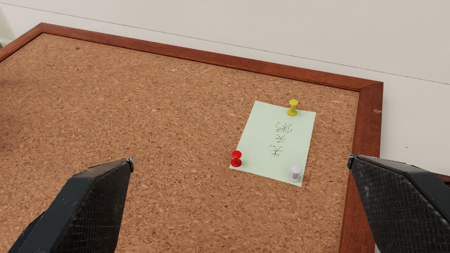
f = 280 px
Robot, how far forward along the gripper's axis is the green note at x=273, y=142 from your fingertips, in meters? Tell me briefly. Answer: Estimated 0.099 meters.
Along the gripper's axis, how far is the surface at x=91, y=102 ahead of the jaws, in meters? Tell me briefly. Answer: About 0.153 meters along the axis.
Quick one: lateral offset from the jaws to the green note at x=273, y=142, in meters? Tell me briefly. Answer: 0.035 meters right or so.
Suppose you drive the end effector forward by 0.22 meters. Would you still come up short of the surface at x=81, y=125? Return a boolean. Answer: False
